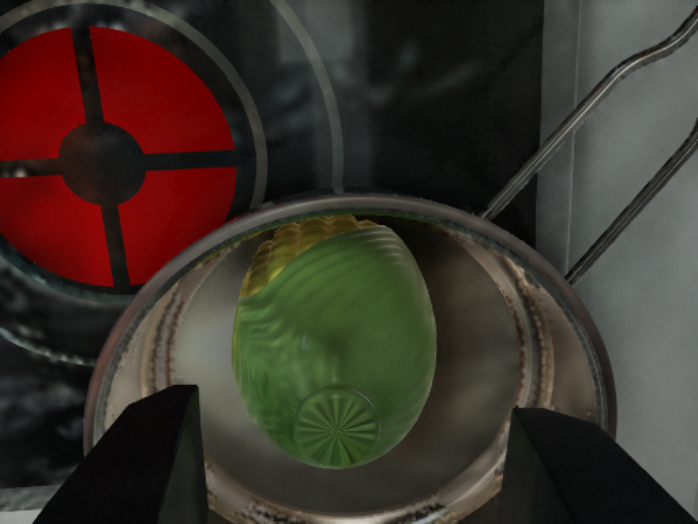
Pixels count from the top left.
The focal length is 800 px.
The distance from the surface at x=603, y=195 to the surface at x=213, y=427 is 9.7 centimetres.
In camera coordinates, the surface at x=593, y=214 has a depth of 16.6 centimetres.
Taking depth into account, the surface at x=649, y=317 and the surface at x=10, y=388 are 13.9 centimetres apart.
